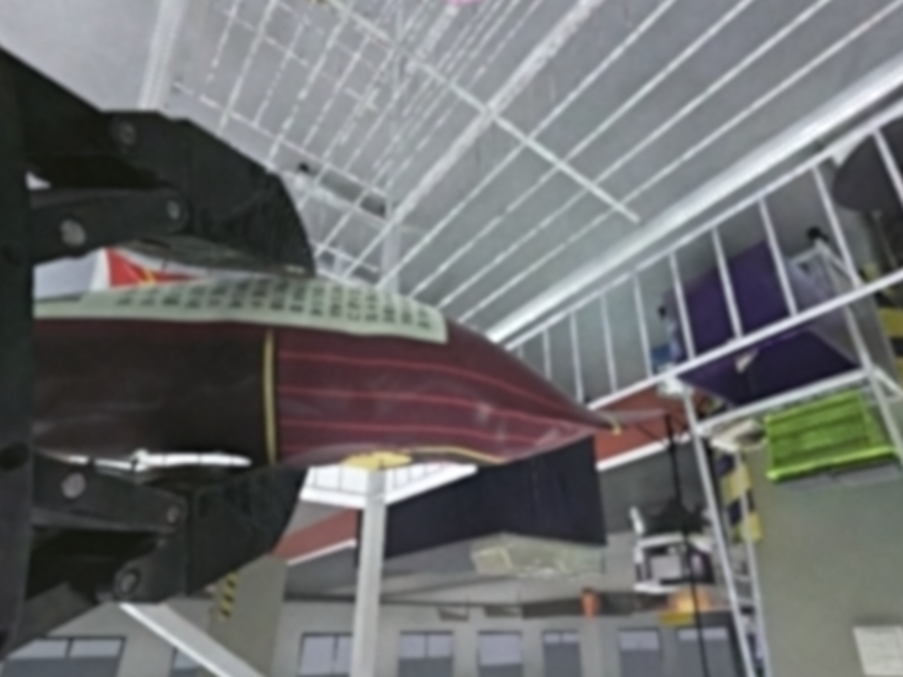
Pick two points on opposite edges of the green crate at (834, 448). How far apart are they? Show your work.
Actual span ≈ 26.9 cm
Opposite edges: (816, 400), (840, 486)
Apparent span = √((840 - 816)² + (486 - 400)²) = 89 px
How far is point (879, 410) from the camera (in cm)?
139.3
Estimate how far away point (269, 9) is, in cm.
20.6
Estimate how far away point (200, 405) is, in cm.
14.0
